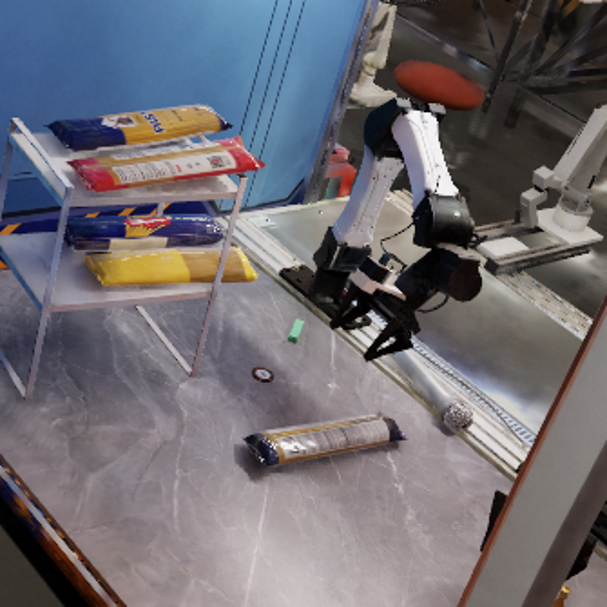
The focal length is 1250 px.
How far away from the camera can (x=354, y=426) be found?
195.4 cm

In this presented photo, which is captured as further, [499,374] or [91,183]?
[499,374]

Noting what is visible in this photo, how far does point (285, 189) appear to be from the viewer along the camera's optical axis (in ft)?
8.589

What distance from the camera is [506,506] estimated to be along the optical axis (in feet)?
3.514

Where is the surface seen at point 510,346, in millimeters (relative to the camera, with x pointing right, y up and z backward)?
(391, -82, -2377)

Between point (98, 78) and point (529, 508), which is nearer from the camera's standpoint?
point (529, 508)

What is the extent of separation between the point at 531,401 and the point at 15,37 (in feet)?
3.550

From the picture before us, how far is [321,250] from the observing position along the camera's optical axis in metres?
2.271

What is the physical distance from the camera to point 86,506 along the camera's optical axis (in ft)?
5.548

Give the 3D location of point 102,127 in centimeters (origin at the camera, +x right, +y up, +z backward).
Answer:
(-29.6, 25.8, -182.7)

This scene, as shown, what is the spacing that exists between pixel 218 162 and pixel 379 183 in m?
0.433

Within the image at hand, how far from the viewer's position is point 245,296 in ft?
7.452

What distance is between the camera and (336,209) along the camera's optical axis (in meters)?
2.677

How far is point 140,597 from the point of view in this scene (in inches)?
62.20

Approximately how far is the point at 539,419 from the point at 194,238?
686 millimetres

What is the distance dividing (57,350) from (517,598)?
110.7cm

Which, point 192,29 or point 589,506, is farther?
point 192,29
